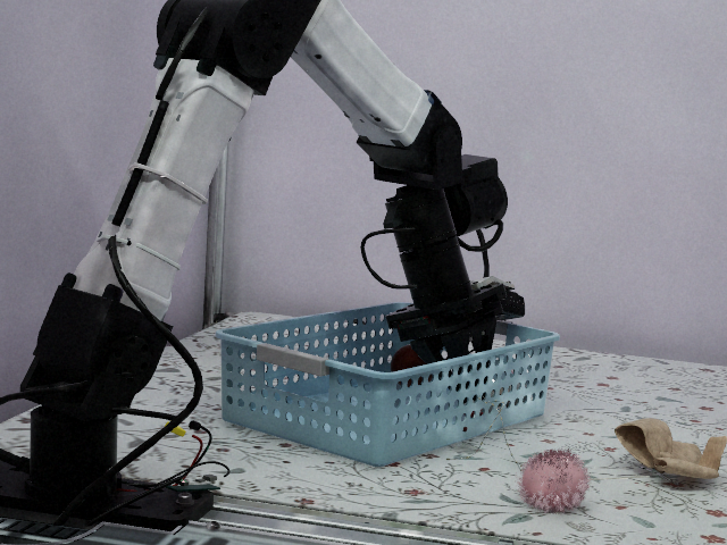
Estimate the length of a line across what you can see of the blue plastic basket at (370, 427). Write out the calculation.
True size: about 32.6 cm
Edge pixels: (221, 409), (551, 358)
Size in the image = sqrt((551 - 221)^2 + (409 - 358)^2) = 334 px
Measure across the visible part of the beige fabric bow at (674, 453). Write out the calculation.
True size: about 8.9 cm
Edge pixels: (619, 440), (720, 465)
Size in the image = sqrt((720 - 619)^2 + (465 - 440)^2) = 104 px
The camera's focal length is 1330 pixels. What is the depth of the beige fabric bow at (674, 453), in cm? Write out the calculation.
Distance from the camera = focal length * true size / size in the image = 1330 * 8.9 / 104 = 113.8 cm
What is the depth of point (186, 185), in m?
1.000
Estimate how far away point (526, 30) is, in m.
1.664
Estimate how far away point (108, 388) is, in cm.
96.0
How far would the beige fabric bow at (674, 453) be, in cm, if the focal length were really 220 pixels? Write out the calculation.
Distance from the camera = focal length * true size / size in the image = 220 * 8.9 / 104 = 18.8 cm
